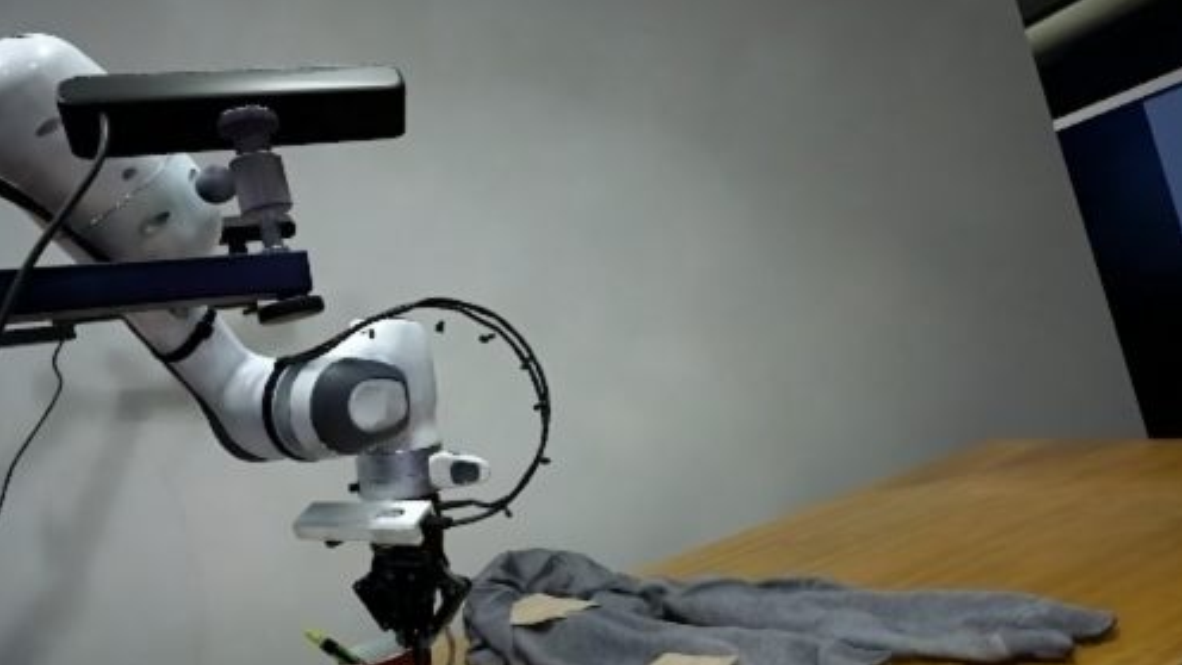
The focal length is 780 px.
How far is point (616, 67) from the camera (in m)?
1.606
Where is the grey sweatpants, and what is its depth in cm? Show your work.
Location: (768, 623)
Edge pixels: (462, 612), (1017, 662)
Apparent size = √((1017 - 462)² + (662 - 612)²) = 557 px
True size ≈ 64.5 cm
Distance = focal length · true size / apparent size = 780 · 64.5 / 557 = 90.3 cm
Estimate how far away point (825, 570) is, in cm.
107.7
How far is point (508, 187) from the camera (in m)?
1.479
